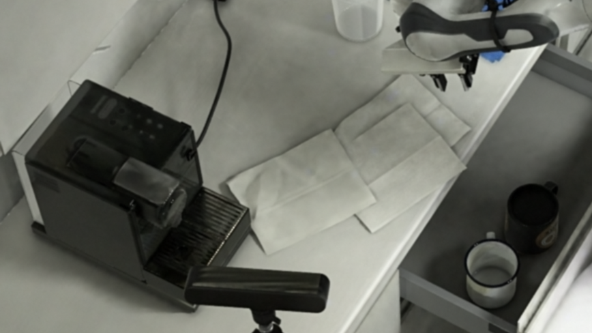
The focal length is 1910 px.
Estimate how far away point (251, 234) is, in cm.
303.8
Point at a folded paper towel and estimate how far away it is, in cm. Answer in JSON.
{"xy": [406, 149], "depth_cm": 312.3}
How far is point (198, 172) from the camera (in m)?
2.96
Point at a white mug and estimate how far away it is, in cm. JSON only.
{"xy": [493, 282], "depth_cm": 320.2}
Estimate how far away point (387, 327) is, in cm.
315.3
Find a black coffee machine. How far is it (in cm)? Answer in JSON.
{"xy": [107, 180], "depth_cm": 280.6}
